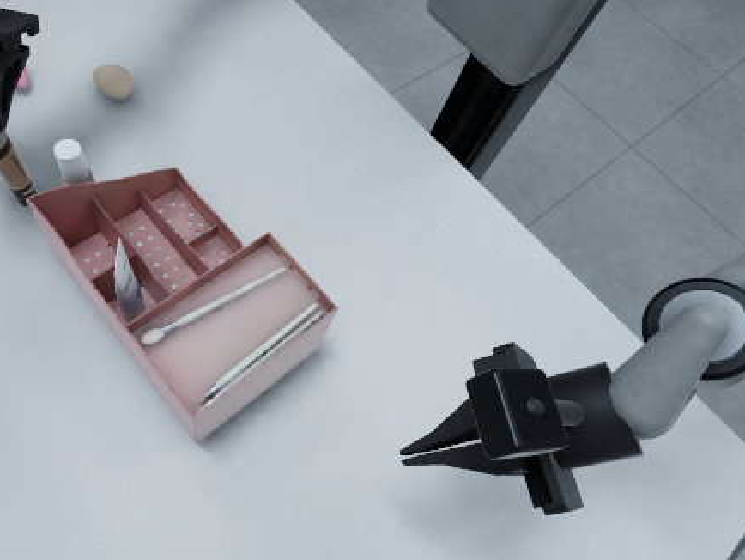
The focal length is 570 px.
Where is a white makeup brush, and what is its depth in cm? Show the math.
Position in the image: (151, 334)
Edge pixels: (142, 341), (284, 270)
Size in pixels = √((284 − 142)² + (341 − 270)²) = 159 px
Real size ≈ 14.4 cm
Depth = focal length × real size ÷ size in pixels = 570 × 14.4 ÷ 159 = 51.6 cm
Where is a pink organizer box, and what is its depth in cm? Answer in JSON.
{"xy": [201, 346], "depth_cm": 49.8}
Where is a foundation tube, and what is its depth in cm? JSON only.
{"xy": [4, 146], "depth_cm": 55.6}
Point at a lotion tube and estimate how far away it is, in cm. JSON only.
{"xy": [131, 298], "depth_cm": 51.4}
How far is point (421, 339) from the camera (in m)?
0.633
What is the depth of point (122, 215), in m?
0.641
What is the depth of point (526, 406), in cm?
28.2
